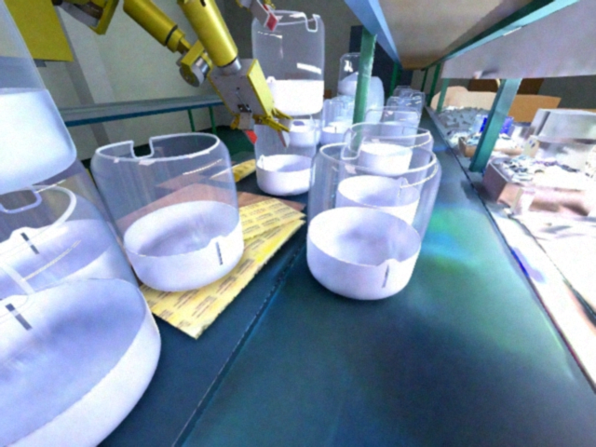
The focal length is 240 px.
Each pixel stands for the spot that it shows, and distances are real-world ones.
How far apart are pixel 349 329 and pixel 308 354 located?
0.07m

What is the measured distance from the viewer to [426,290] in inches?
14.99

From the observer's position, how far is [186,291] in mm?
368

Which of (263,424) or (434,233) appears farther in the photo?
(434,233)

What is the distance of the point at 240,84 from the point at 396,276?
1.352 ft

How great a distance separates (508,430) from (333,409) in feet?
0.54

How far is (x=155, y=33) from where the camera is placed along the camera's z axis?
76.4 cm

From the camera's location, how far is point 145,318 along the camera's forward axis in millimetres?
254

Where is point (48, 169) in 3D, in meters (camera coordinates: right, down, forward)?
(-0.231, -0.050, 0.224)

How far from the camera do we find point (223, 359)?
0.942ft

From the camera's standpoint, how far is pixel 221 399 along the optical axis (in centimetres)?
25.0

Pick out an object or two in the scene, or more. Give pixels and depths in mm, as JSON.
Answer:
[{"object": "yellow label sheet", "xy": [274, 217], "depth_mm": 545}, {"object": "green post", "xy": [362, 100], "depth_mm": 877}, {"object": "clear white container", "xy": [359, 238], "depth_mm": 298}]

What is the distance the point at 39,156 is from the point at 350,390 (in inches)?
14.72

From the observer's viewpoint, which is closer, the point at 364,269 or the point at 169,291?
the point at 364,269

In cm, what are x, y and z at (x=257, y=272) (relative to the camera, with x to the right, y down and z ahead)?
(-6.7, 8.1, 40.3)

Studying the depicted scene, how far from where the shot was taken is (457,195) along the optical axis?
0.69m

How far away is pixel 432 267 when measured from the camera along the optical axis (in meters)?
0.43

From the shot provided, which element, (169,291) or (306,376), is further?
(169,291)
